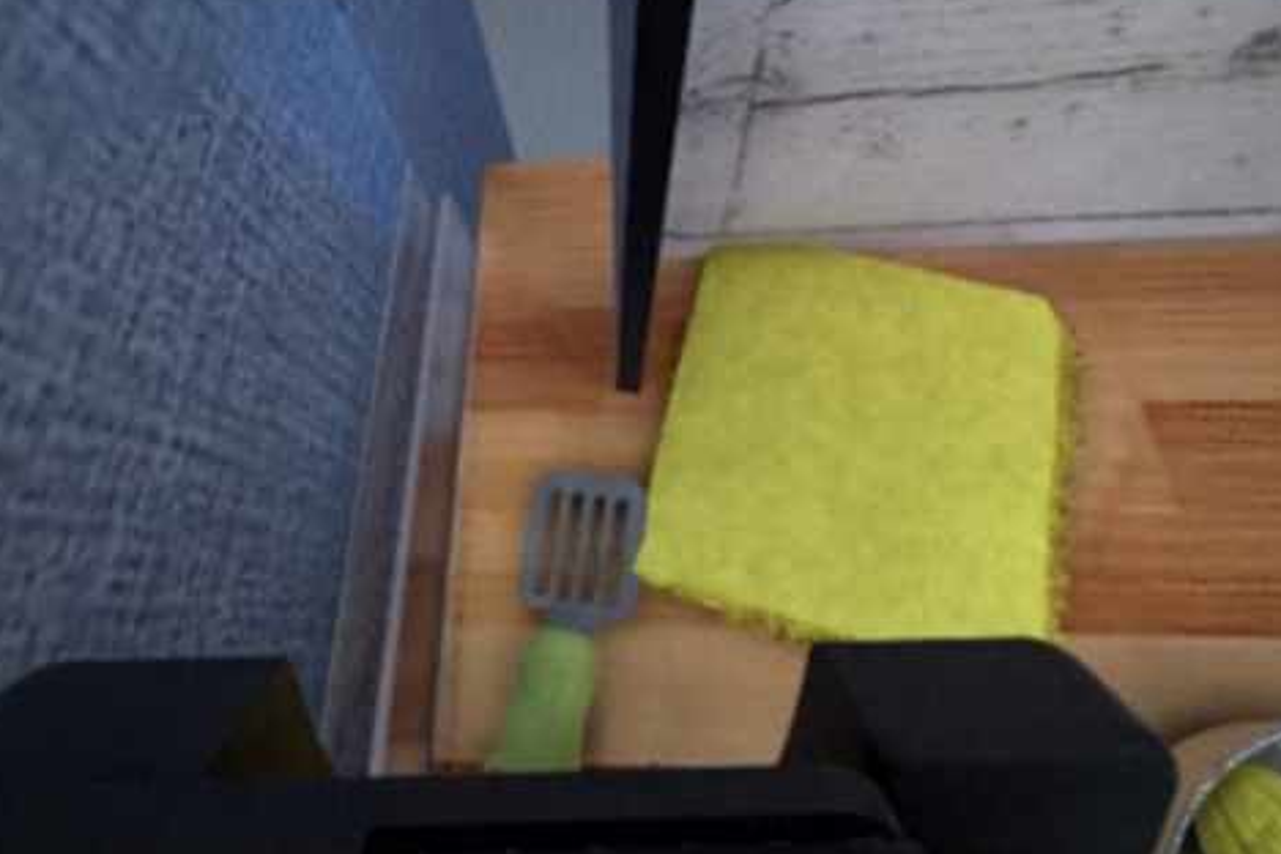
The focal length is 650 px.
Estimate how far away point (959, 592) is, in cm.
16.1
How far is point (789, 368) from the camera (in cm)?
18.6
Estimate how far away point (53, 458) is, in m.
0.09
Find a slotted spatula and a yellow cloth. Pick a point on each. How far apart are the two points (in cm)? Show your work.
Slotted spatula: pixel (562, 658), depth ≈ 15.4 cm
Yellow cloth: pixel (817, 425), depth ≈ 17.9 cm
Offset in the image plane ≈ 8.7 cm
Depth offset = 17.9 − 15.4 = 2.5 cm
Total distance = √(offset in the image plane² + depth offset²) = √(8.7² + 2.5²) = 9.1 cm
